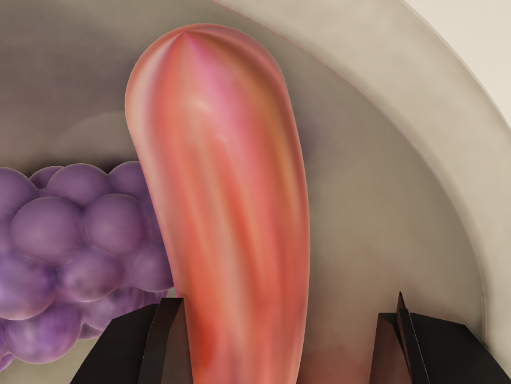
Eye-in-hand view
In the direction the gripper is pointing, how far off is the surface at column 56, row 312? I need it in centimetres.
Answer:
0.8 centimetres.
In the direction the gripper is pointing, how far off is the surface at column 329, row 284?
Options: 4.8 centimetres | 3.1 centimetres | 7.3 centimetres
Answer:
3.1 centimetres
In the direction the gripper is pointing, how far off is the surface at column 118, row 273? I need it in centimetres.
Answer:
1.3 centimetres.
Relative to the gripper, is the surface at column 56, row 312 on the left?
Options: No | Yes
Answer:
Yes
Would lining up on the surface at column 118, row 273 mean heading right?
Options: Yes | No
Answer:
No
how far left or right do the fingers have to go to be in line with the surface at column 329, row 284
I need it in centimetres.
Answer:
Right: 1.2 centimetres.
